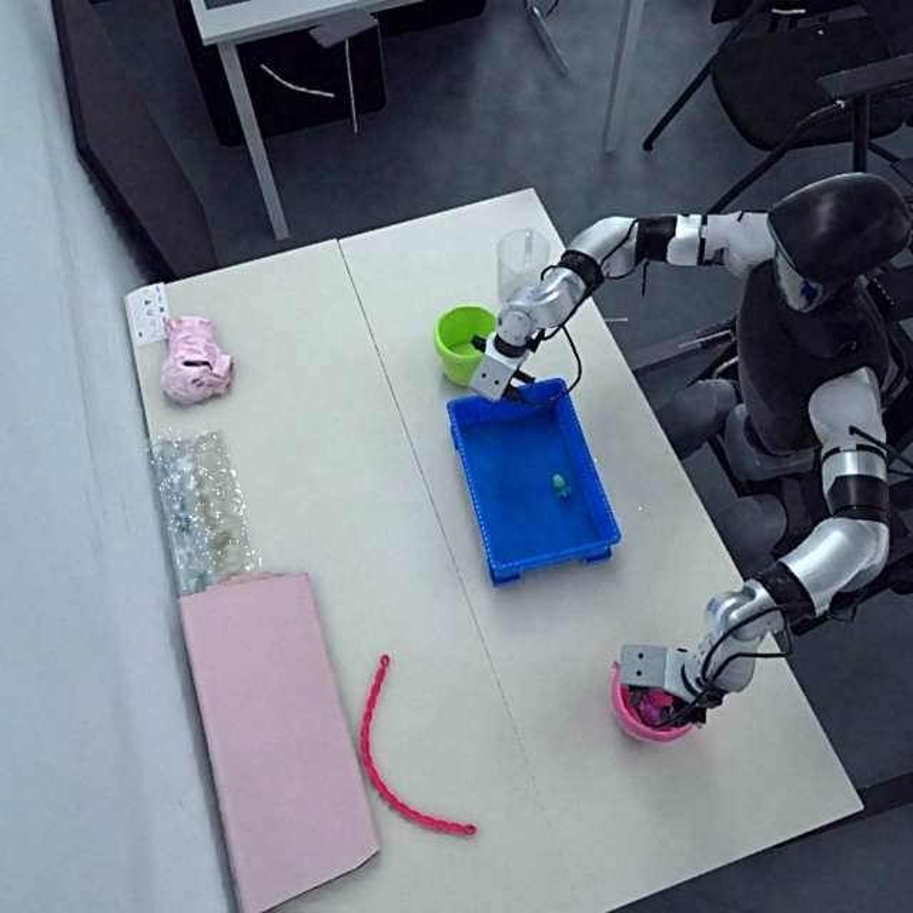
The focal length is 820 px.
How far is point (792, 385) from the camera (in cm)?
101.8
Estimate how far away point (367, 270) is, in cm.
153.6
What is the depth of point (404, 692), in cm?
116.7
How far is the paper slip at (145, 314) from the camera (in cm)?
144.6
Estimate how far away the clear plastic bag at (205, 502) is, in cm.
125.0
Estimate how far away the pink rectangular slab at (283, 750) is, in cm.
108.0
